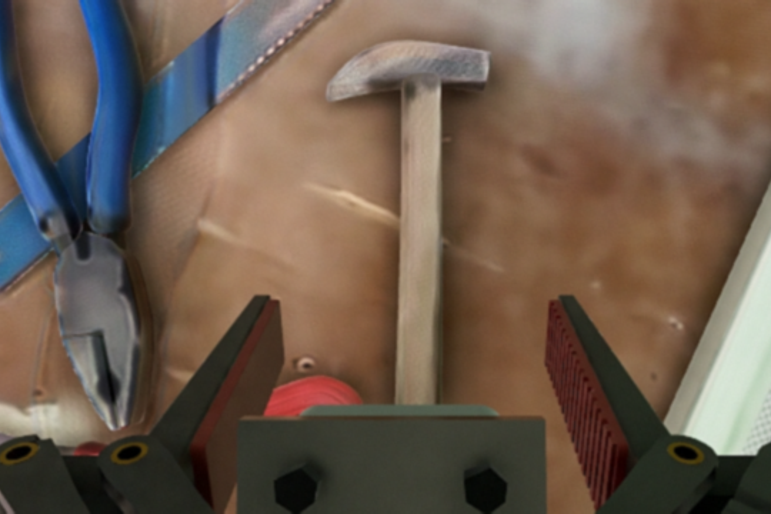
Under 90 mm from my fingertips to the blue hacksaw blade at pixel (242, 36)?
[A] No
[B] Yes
[A] No

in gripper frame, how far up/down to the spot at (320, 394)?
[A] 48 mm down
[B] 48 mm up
[A] 48 mm down

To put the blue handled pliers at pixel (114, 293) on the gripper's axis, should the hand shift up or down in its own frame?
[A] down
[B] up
[A] down

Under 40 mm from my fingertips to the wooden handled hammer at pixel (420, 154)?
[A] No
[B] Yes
[A] No

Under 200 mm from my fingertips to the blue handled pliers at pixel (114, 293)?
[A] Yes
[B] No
[A] Yes

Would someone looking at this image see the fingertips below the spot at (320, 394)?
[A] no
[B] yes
[A] no

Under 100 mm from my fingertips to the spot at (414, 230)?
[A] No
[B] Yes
[B] Yes

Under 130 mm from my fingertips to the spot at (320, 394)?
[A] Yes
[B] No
[A] Yes

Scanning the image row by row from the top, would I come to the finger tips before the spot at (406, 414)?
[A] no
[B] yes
[B] yes

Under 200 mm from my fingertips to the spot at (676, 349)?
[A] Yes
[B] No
[A] Yes

